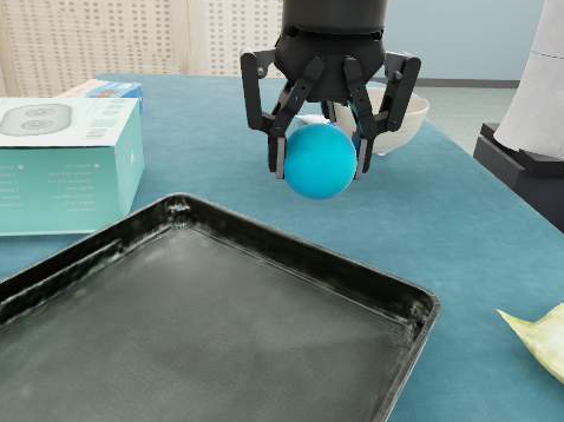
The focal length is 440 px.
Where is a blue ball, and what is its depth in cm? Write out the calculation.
Pixel: (316, 147)
Endpoints: (319, 122), (319, 198)
Size in the image = 198 - 122 = 76 px
Actual size ≈ 6.2 cm
Depth = focal length × actual size / size in the image = 440 × 6.2 / 76 = 35.9 cm
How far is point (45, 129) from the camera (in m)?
0.447
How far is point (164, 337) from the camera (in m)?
0.329
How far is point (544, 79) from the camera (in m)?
0.634
